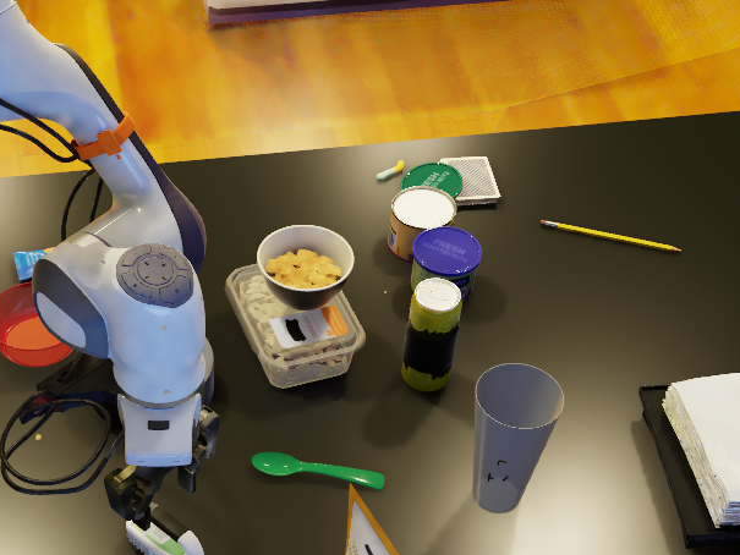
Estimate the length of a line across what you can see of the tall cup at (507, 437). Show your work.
True span ≈ 7.9 cm
Opposite edges: (474, 437), (547, 439)
Span in pixels = √((547 - 474)² + (439 - 437)²) = 73 px
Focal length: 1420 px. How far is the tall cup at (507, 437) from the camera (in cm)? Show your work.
Depth = focal length × true span / span in pixels = 1420 × 7.9 / 73 = 153.7 cm
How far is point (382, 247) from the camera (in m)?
1.92
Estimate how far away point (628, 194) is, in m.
2.00
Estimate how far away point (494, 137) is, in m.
2.08
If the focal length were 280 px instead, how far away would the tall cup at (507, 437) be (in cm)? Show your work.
Depth = focal length × true span / span in pixels = 280 × 7.9 / 73 = 30.3 cm
